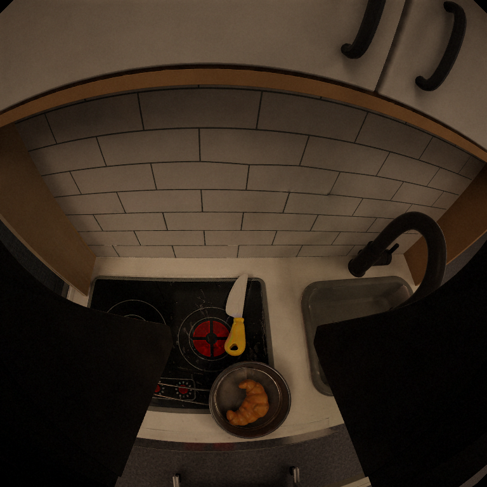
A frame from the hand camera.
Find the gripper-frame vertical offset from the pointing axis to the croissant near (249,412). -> Down by 0.189 m.
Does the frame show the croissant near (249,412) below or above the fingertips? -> Below.
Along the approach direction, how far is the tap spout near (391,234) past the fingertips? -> 0.183 m.
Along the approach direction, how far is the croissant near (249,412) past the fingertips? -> 0.063 m.
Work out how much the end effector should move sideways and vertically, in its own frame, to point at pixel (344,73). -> Right by 0.053 m, up by 0.128 m.
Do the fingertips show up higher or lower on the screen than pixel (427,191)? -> Lower.
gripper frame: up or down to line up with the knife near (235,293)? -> Down.
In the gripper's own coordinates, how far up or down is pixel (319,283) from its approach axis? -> Down by 0.102 m.
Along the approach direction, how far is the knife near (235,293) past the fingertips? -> 0.204 m.
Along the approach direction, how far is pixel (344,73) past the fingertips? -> 0.033 m.
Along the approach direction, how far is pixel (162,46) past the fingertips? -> 0.020 m.
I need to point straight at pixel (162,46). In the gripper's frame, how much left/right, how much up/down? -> Left by 0.037 m, up by 0.135 m.
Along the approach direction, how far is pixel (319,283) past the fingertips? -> 0.230 m.
